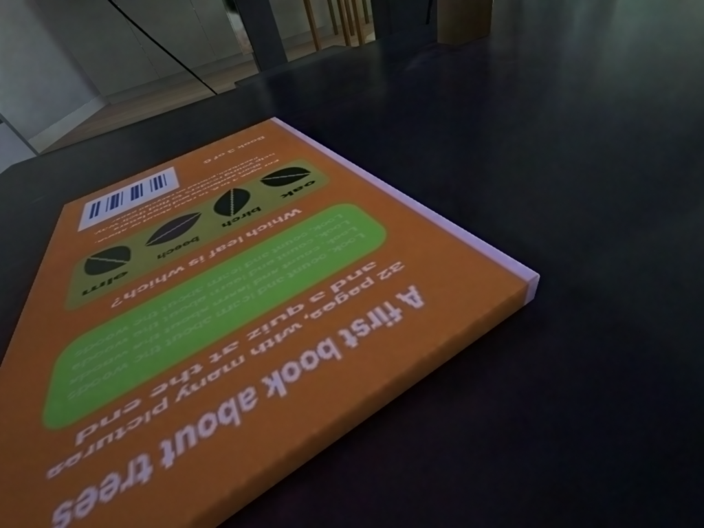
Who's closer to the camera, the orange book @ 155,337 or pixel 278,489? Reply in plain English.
Going with pixel 278,489.
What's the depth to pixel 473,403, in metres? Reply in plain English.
0.064 meters from the camera.
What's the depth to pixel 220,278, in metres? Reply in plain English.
0.097 meters.
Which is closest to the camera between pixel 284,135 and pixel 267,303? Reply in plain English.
Pixel 267,303 is closer.
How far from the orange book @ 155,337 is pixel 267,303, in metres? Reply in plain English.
Around 0.032 meters, point to point.
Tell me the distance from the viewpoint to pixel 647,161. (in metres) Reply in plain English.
Its depth is about 0.106 meters.
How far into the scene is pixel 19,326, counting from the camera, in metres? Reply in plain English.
0.102 meters or so.
